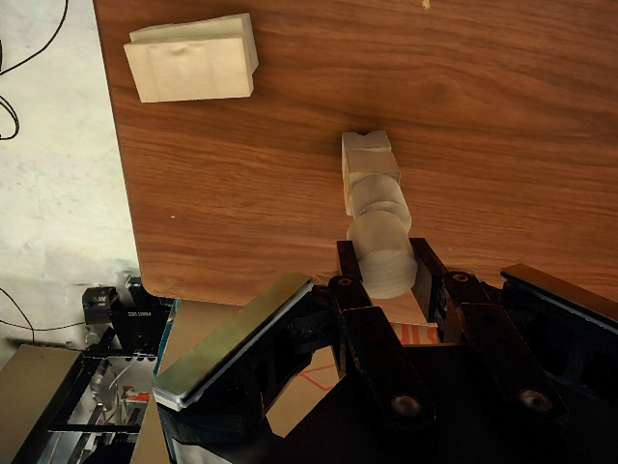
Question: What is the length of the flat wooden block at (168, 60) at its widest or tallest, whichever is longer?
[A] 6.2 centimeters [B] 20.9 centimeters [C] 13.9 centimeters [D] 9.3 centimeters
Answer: A

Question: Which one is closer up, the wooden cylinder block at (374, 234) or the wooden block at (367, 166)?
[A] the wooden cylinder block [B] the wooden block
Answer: A

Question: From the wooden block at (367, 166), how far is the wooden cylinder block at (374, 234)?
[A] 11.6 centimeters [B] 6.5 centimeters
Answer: B

